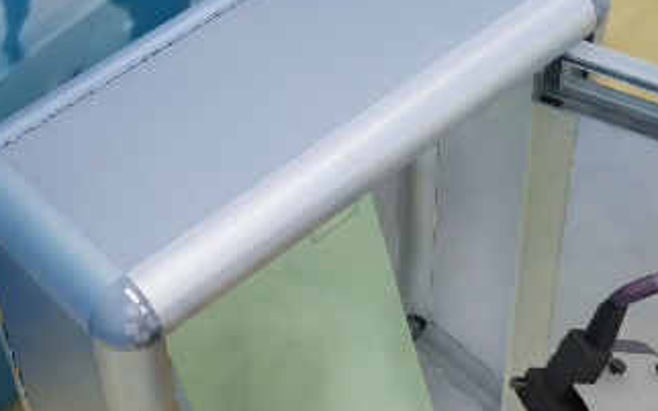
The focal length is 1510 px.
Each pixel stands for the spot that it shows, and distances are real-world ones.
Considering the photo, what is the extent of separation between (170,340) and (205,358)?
0.020 meters

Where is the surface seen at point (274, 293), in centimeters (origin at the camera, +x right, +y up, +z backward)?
(-2.2, -3.5, -60.1)

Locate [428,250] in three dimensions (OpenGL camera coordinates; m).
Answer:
(0.046, -0.021, -0.709)

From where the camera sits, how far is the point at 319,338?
624 millimetres

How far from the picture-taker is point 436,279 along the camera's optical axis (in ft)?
2.363

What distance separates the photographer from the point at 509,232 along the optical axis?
64.6 centimetres

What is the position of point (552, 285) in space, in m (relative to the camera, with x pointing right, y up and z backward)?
(0.089, -0.032, -0.602)

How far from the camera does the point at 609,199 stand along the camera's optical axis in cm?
55.1

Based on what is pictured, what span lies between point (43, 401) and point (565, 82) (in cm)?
21.3

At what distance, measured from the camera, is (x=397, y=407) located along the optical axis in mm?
667

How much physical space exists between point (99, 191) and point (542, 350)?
0.832 ft

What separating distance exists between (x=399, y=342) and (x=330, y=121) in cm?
21.0

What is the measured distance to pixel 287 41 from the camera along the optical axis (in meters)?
0.491

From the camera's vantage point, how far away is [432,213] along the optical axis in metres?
0.687

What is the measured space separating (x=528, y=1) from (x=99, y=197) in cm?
15.7

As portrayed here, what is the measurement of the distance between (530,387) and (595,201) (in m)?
0.098

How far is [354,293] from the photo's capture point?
0.630m

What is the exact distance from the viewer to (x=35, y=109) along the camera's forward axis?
1.546 feet
